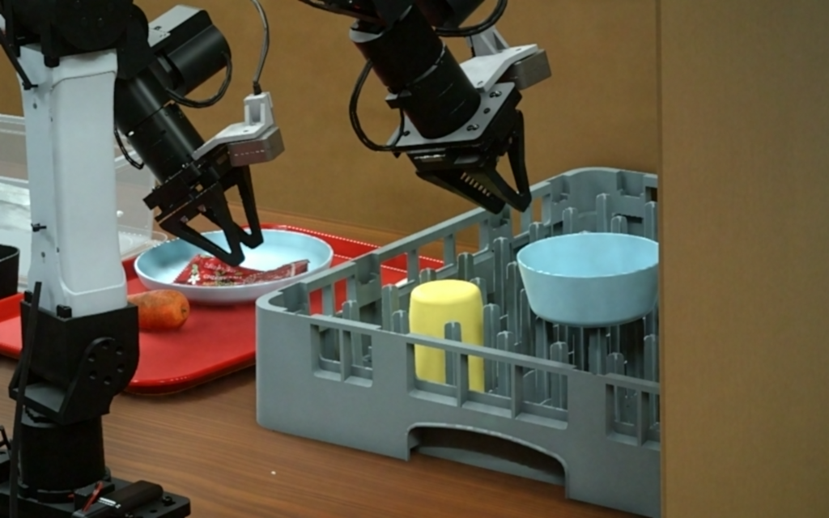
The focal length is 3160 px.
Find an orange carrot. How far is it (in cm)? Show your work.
Location: (162, 308)
Endpoints: (158, 289), (158, 329)
Span in the image = 329 - 289 = 40 px
True span ≈ 3.5 cm
Distance = focal length * true span / span in the image = 3160 * 3.5 / 40 = 276.5 cm
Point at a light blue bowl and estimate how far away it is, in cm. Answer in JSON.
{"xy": [614, 280], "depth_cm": 246.1}
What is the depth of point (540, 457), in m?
2.432
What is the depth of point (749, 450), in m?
2.032
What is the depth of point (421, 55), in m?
2.420
